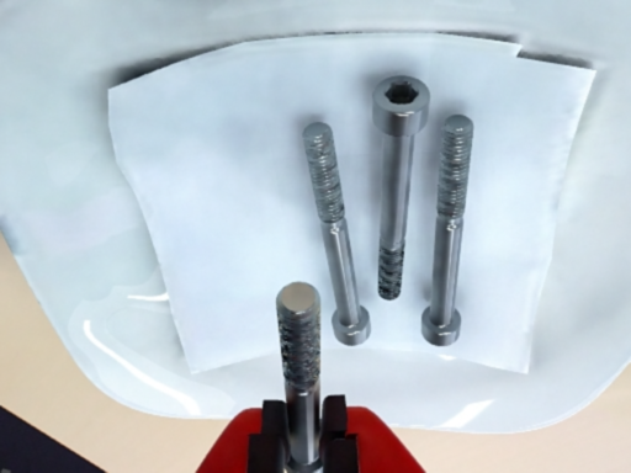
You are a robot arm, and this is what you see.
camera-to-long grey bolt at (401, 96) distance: 11.2 cm.
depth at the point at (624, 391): 22.1 cm.
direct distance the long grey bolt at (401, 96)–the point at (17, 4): 6.2 cm.
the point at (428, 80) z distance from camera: 11.4 cm.
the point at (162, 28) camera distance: 9.6 cm.
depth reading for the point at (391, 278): 15.1 cm.
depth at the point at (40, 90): 10.1 cm.
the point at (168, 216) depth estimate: 14.1 cm.
